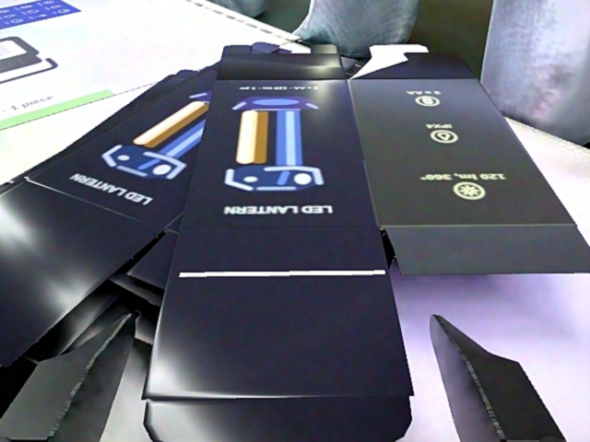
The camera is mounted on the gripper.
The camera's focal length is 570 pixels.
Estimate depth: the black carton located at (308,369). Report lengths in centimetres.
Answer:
Approximately 16.4 centimetres
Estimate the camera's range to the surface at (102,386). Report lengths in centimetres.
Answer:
Approximately 14.2 centimetres
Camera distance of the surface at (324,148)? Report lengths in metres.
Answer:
Approximately 0.262 metres
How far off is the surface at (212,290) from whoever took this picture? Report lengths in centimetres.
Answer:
Approximately 18.9 centimetres
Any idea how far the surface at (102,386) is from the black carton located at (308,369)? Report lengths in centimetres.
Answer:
Approximately 5.6 centimetres
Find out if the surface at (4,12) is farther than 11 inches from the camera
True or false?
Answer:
True
